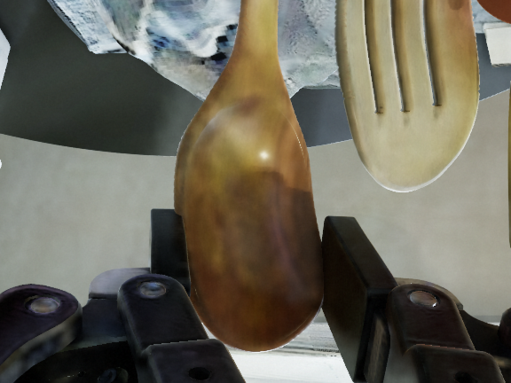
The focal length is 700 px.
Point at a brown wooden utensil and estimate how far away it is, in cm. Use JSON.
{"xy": [242, 263], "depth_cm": 16.5}
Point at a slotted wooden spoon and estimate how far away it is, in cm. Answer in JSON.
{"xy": [366, 87], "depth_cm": 20.5}
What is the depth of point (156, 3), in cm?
51.2
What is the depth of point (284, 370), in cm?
96.4
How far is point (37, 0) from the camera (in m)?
0.580
